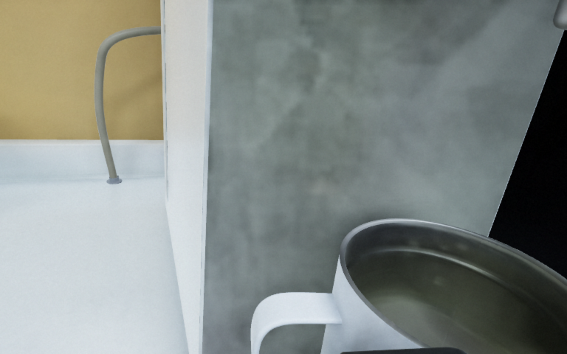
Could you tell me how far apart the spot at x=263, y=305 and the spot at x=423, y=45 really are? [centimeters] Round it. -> Approximately 12 centimeters.
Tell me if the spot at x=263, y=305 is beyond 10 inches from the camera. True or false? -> False.
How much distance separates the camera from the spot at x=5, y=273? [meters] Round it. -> Approximately 0.26 meters.
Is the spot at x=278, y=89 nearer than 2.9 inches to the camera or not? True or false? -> False.
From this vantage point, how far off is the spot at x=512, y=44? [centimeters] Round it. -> Approximately 15 centimeters.
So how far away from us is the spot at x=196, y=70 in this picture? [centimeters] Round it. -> Approximately 13 centimeters.
